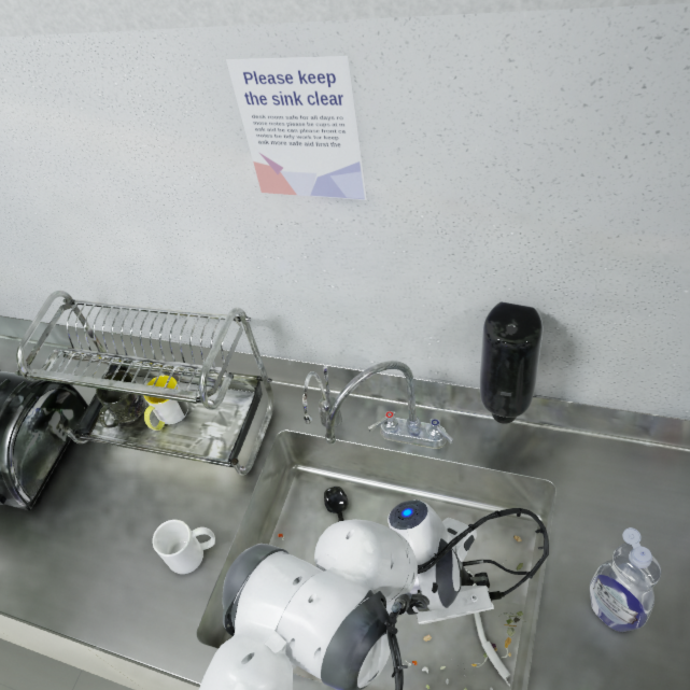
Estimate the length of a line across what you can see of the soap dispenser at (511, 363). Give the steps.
Physical size ≈ 10.1 cm
Opposite edges: (481, 359), (538, 367)
Size in pixels = √((538 − 481)² + (367 − 359)²) = 58 px
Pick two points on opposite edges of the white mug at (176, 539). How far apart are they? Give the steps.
Physical size ≈ 12.1 cm
Opposite edges: (158, 527), (202, 557)
Size in pixels = √((202 − 158)² + (557 − 527)²) = 53 px
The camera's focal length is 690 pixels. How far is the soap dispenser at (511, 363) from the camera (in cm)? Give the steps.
Distance = focal length × physical size / size in pixels = 690 × 10.1 / 58 = 120.2 cm
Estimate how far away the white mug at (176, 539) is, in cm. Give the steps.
Distance = focal length × physical size / size in pixels = 690 × 12.1 / 53 = 157.5 cm
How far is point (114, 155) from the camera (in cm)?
131.6
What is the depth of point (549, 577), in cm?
132.6
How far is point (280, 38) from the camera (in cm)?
100.3
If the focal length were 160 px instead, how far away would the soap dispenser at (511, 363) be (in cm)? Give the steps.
Distance = focal length × physical size / size in pixels = 160 × 10.1 / 58 = 27.9 cm
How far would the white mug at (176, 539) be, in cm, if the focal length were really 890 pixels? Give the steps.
Distance = focal length × physical size / size in pixels = 890 × 12.1 / 53 = 203.2 cm
